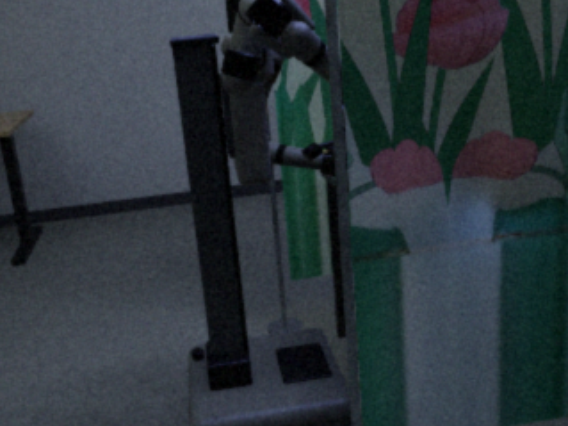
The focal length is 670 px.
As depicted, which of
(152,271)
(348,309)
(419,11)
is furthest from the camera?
(152,271)

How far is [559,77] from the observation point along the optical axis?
4.580 feet

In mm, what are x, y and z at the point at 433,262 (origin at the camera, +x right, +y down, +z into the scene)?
(342, 113, 1546)

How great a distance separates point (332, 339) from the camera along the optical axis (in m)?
2.636

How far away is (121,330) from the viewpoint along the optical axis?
9.338 feet

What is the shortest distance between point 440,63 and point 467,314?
601 mm

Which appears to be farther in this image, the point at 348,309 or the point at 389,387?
the point at 389,387

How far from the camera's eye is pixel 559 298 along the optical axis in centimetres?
163.2

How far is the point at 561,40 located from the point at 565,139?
22.5 cm

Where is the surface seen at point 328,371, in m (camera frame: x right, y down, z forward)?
(0.135, 0.480, 2.071)

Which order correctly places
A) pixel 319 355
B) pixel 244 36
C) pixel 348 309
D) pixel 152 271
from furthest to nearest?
pixel 152 271, pixel 319 355, pixel 244 36, pixel 348 309

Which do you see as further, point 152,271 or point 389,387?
point 152,271

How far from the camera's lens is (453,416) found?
168.9 cm

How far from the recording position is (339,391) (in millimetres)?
1985

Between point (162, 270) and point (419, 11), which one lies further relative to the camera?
point (162, 270)

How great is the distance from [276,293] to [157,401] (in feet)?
2.850

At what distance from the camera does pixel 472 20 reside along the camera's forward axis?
1.355 meters

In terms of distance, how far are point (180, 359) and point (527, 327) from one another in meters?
1.395

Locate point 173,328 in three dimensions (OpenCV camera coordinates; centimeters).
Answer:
(-45.9, 47.9, 282.4)

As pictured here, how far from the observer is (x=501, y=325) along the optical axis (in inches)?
64.16

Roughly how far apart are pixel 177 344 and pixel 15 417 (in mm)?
640

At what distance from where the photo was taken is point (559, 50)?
1.376 metres

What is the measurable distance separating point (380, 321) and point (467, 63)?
2.011ft
